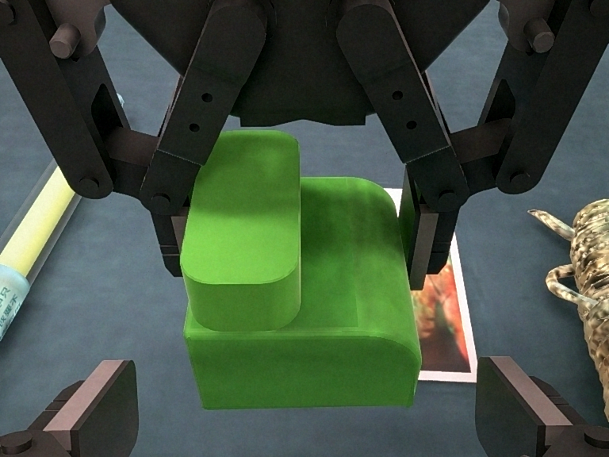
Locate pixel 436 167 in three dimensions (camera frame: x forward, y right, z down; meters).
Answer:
(0.152, 0.034, -0.016)

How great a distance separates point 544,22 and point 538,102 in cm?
1.8

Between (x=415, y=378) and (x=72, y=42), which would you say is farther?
(x=415, y=378)

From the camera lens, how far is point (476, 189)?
16.4cm

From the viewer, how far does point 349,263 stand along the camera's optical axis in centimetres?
16.3

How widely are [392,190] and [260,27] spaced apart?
272 millimetres

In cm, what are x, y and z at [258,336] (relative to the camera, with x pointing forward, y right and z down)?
(14.8, -1.2, 2.7)

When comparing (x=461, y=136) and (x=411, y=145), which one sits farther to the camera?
(x=461, y=136)

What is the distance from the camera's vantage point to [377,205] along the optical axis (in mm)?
184

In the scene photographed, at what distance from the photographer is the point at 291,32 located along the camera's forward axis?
0.127 metres

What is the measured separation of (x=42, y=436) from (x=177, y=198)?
7.3cm

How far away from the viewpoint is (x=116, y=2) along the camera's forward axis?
0.123 m

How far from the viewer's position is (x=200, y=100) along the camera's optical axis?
132 millimetres

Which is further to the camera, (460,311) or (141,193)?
(460,311)

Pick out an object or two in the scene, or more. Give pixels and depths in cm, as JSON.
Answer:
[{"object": "green block", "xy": [326, 284], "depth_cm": 15.8}]

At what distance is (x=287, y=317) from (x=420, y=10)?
0.078m

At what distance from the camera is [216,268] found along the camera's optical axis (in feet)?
0.451

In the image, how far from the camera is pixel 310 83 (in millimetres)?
136
